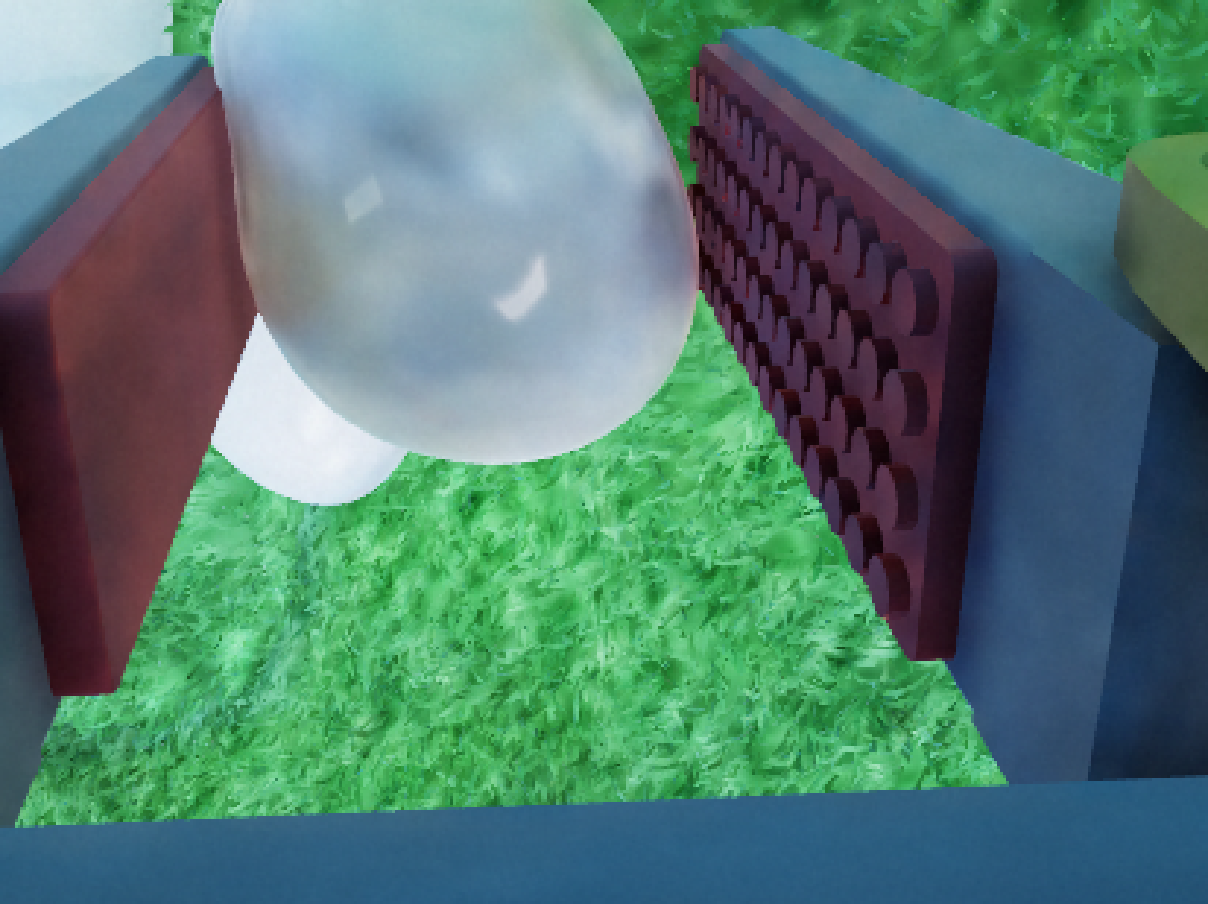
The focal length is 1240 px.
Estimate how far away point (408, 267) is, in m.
0.094
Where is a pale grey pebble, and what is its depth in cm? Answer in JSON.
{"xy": [410, 294], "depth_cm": 9.5}
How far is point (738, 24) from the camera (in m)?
0.140
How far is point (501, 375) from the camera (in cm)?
9.9
